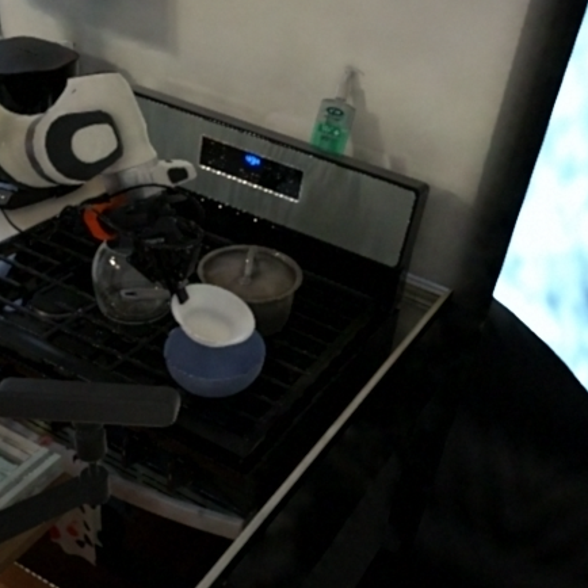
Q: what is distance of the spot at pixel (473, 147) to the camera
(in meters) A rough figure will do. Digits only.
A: 1.4
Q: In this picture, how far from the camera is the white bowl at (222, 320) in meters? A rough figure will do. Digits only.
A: 1.2
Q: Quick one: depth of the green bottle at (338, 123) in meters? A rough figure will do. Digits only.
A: 1.5
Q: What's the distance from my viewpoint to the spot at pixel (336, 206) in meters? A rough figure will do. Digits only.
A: 1.5
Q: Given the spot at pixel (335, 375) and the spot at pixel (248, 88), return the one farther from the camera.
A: spot at pixel (248, 88)
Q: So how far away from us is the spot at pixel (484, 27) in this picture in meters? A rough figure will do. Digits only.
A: 1.3
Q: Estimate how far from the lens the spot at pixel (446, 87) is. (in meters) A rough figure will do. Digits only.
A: 1.4
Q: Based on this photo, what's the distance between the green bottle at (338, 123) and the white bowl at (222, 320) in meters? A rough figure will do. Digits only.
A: 0.5
